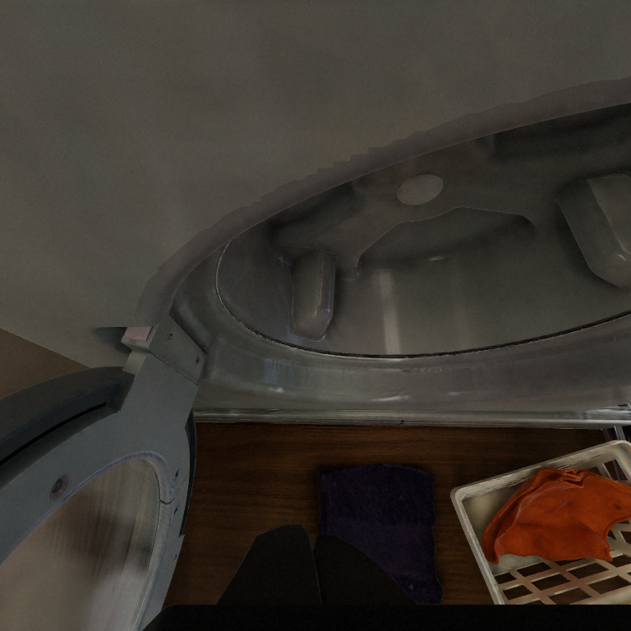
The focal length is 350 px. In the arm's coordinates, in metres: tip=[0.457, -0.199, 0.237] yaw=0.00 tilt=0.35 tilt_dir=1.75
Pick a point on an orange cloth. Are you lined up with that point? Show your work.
Orange cloth: pixel (535, 515)
Where the gripper would land: (302, 483)
Error right in the image ≈ 0.199 m
Error up in the image ≈ -0.023 m
Image right, in the arm's axes = (cos(yaw), sin(yaw)) = (cos(0.00), sin(0.00)) = (1.000, 0.000)
Image up, in the arm's axes = (-sin(yaw), cos(yaw)) = (0.000, 1.000)
Move = error right × image right + error up × image up = 0.199 × (1.000, 0.000) + (-0.023) × (0.000, 1.000) = (0.199, -0.023) m
Goal = tip + move = (0.457, -0.199) + (0.199, -0.023) = (0.656, -0.222) m
Distance to move = √(0.199² + (-0.023)²) = 0.200 m
Lined up (within 0.02 m)? 0.200 ≥ 0.02, so no
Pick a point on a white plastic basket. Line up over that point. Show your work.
White plastic basket: pixel (477, 513)
Where the gripper would land: (302, 483)
Error right in the image ≈ 0.160 m
Error up in the image ≈ -0.025 m
Image right, in the arm's axes = (cos(yaw), sin(yaw)) = (cos(0.00), sin(0.00)) = (1.000, 0.000)
Image up, in the arm's axes = (-sin(yaw), cos(yaw)) = (0.000, 1.000)
Move = error right × image right + error up × image up = 0.160 × (1.000, 0.000) + (-0.025) × (0.000, 1.000) = (0.160, -0.025) m
Goal = tip + move = (0.457, -0.199) + (0.160, -0.025) = (0.617, -0.224) m
Distance to move = √(0.160² + (-0.025)²) = 0.162 m
Lined up to begin with (within 0.02 m)? 0.162 ≥ 0.02, so no
